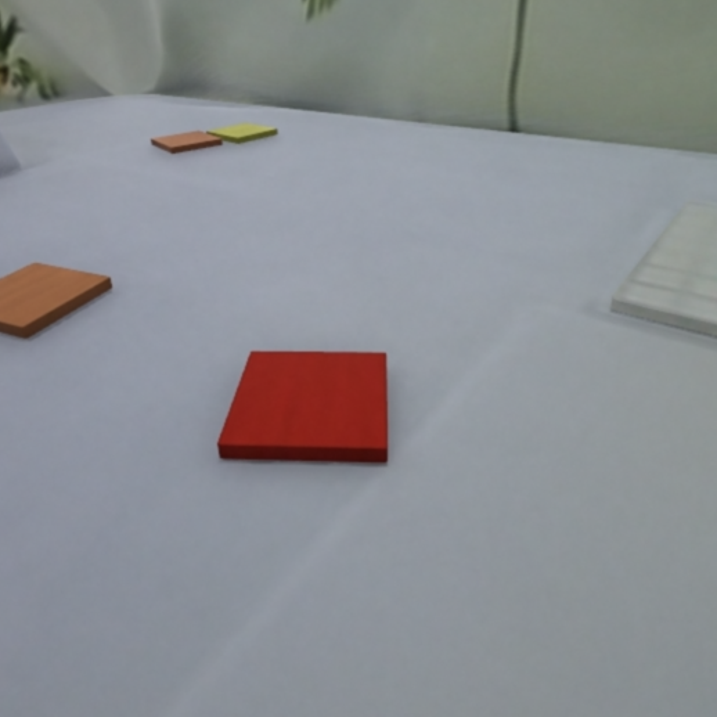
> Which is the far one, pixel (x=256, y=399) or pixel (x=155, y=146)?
Pixel (x=155, y=146)
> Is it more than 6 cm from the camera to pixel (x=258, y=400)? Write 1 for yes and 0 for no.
1
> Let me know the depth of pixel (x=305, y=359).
Roughly 11 cm
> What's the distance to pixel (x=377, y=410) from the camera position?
Roughly 9 cm
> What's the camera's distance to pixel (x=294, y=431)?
Roughly 9 cm
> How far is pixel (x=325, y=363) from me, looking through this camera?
Roughly 10 cm
